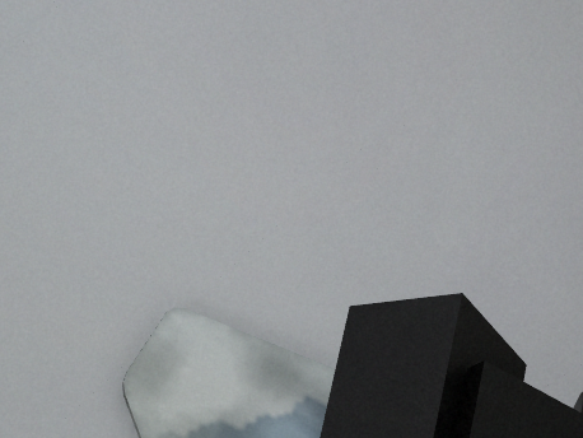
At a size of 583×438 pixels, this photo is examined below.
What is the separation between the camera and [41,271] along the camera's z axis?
62.4cm

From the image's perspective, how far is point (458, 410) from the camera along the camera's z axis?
1.509 ft

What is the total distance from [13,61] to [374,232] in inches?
3.68

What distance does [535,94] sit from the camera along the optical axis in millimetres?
692

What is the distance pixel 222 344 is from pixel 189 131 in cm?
5.5

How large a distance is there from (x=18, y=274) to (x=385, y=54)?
116 mm

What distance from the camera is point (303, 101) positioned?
0.668 m

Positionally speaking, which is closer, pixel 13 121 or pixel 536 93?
pixel 13 121

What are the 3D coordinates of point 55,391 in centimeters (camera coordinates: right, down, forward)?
(-5.2, 3.8, 61.2)

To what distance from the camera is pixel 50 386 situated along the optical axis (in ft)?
2.008

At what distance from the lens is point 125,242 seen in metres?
0.634

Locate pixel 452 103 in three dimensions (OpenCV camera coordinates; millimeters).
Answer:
(39, -28, 683)

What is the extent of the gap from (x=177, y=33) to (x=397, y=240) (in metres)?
0.072

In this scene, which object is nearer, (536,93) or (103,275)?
(103,275)

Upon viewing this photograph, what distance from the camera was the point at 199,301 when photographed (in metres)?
0.634

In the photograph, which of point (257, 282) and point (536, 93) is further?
point (536, 93)

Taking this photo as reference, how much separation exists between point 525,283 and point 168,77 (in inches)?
3.85

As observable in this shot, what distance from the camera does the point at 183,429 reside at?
61.6 cm

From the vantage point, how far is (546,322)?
66.4cm

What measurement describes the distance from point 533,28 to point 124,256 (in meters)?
0.132

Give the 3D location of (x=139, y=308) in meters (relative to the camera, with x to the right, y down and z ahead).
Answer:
(-0.034, 0.020, 0.628)
